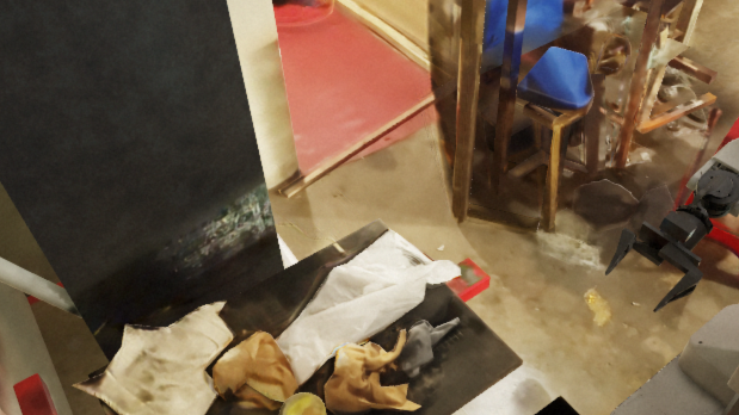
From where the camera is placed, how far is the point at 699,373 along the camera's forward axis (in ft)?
5.62

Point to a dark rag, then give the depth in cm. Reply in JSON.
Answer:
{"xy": [427, 340], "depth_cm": 109.2}

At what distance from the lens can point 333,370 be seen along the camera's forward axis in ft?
3.55

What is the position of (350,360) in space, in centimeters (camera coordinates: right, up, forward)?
(-3.0, -24.2, 104.2)

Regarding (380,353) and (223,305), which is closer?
(380,353)

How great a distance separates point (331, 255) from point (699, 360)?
1.05 m

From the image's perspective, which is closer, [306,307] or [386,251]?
[306,307]

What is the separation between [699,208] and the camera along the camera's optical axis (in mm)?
1064

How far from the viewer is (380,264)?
1.21m

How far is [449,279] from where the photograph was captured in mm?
1196

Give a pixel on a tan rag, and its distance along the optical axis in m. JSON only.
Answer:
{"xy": [346, 391], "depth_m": 1.017}

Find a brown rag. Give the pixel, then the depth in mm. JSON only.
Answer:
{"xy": [266, 376], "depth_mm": 1060}

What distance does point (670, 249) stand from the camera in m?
1.05

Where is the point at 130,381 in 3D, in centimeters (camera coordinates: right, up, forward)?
(-38.5, -28.0, 105.8)

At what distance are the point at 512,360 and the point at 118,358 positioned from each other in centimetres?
65.1

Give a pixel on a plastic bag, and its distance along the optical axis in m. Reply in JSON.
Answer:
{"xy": [381, 299], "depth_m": 1.148}

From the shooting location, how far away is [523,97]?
2167 millimetres

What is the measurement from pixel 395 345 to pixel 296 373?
0.550ft

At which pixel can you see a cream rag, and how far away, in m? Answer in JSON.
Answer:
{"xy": [142, 381], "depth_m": 1.050}

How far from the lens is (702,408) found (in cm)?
168.7

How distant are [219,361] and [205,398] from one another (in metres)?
0.06
